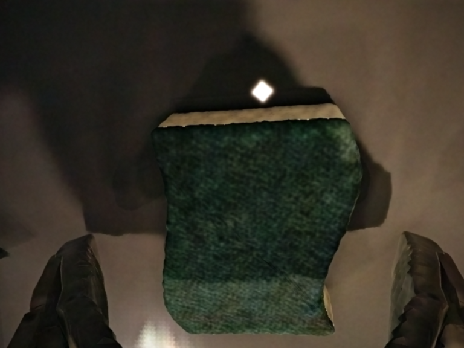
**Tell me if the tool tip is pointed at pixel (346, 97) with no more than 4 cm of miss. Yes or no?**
No

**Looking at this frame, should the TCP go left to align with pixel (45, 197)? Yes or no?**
Yes

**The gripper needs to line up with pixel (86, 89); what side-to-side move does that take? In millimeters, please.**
It's 64 mm to the left.

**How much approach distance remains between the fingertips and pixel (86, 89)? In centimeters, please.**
1.5 cm or so.

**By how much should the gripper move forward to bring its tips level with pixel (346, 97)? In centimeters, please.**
1.6 cm more.

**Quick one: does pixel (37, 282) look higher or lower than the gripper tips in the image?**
In the image, pixel (37, 282) appears lower than the gripper tips.

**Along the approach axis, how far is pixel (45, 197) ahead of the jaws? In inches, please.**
0.6 in from the fingertips.

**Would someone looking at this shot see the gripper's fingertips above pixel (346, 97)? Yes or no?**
No.

